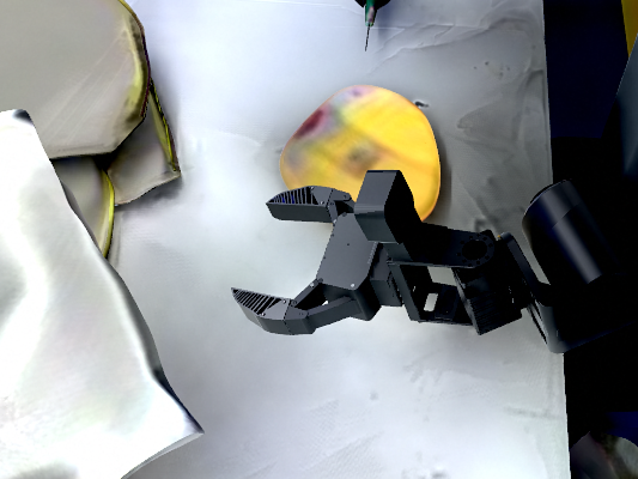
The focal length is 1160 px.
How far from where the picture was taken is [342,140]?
1.298 m

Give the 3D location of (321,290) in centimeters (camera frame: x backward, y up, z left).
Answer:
(-102.9, -4.5, -0.2)

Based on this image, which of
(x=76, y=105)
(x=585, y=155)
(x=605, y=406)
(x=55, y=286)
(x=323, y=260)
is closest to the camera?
(x=55, y=286)

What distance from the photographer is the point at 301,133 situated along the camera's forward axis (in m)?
1.294

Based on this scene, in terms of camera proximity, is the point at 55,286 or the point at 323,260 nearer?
the point at 55,286

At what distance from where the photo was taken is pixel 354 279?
3.274 feet

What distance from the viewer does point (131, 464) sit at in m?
0.846

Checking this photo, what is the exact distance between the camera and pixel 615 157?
149.2 centimetres

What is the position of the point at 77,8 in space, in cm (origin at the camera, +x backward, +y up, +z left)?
(-132.5, 26.5, 27.8)

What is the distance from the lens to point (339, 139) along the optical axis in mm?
1298

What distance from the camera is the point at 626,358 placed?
1.649 m

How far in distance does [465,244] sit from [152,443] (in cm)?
30.5

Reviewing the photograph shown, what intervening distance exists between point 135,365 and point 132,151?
461 millimetres

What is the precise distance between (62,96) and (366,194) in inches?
18.99

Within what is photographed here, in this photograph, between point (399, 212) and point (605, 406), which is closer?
point (399, 212)

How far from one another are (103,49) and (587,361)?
2.663 ft

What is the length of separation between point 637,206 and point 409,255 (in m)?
0.208

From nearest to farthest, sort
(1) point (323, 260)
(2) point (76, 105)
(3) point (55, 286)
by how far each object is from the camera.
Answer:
(3) point (55, 286) < (1) point (323, 260) < (2) point (76, 105)

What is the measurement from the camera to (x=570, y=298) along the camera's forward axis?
92.6 cm

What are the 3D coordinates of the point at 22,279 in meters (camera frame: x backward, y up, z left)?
(-0.920, -0.032, 0.237)

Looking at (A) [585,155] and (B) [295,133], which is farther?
(A) [585,155]

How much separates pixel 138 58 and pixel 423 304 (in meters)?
0.465

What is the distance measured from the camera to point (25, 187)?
3.174ft
